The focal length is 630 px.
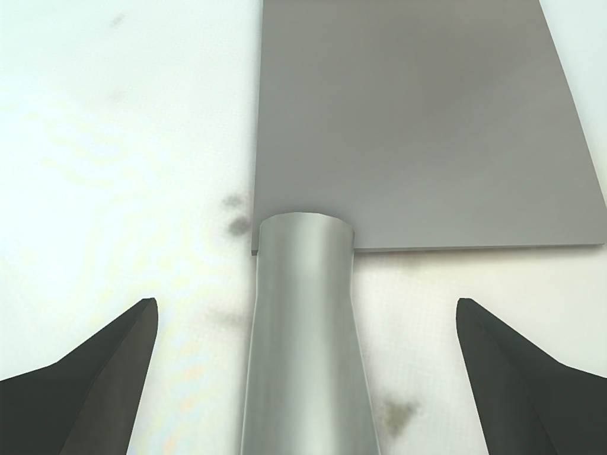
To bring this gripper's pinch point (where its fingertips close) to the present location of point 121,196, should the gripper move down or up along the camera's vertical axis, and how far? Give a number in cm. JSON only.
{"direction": "up", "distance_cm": 2.2}

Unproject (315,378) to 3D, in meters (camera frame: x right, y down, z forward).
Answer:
(0.002, 0.030, 0.126)

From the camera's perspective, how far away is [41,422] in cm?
7.3

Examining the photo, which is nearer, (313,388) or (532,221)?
(313,388)

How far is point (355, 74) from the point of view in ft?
0.612

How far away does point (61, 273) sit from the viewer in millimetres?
163

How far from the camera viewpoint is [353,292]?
15.6 centimetres

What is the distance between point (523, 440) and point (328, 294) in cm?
6.4

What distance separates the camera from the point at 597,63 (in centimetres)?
19.4

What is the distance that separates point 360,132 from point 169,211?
56 mm

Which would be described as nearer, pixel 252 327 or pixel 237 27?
pixel 252 327

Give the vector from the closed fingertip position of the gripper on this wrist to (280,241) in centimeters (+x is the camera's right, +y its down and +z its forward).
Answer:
(-0.6, -1.0, 3.1)

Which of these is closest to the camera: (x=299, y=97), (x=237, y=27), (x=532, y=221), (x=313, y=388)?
(x=313, y=388)

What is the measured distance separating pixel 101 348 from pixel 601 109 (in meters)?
0.157

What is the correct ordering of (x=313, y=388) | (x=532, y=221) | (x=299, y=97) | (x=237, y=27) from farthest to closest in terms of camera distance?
(x=237, y=27) → (x=299, y=97) → (x=532, y=221) → (x=313, y=388)

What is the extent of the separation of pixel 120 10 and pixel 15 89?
0.152ft

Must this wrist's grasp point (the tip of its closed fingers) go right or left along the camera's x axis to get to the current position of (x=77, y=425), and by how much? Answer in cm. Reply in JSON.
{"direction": "left", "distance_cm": 2.7}

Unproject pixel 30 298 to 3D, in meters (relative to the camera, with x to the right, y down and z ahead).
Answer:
(-0.069, 0.018, 0.160)

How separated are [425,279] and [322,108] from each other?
0.057 m

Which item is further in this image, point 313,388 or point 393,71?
point 393,71

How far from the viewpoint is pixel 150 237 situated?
168 millimetres

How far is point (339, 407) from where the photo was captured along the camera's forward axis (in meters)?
0.123

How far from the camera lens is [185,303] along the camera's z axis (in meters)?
0.157

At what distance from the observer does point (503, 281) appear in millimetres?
155

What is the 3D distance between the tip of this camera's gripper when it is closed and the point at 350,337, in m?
0.023

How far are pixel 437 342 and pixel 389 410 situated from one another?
20mm

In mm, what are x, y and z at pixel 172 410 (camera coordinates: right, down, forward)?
(-29, 41, 142)
